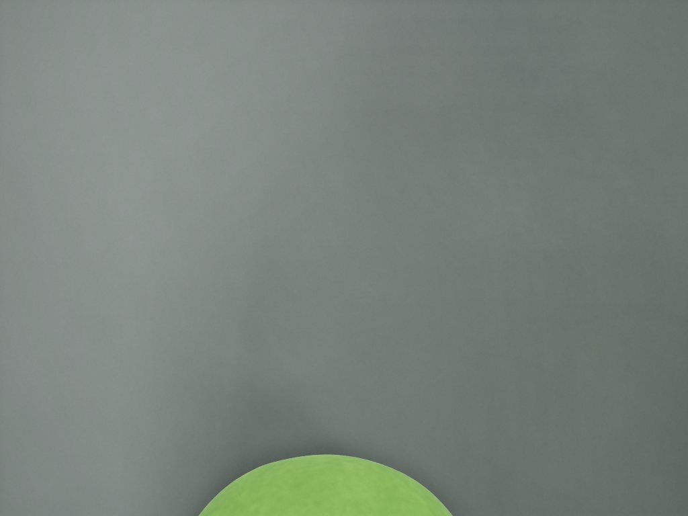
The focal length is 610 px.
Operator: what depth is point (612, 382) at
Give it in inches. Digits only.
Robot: 7.1
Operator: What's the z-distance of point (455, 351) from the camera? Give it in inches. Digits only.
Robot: 7.1
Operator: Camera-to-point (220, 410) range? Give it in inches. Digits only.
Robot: 7.0
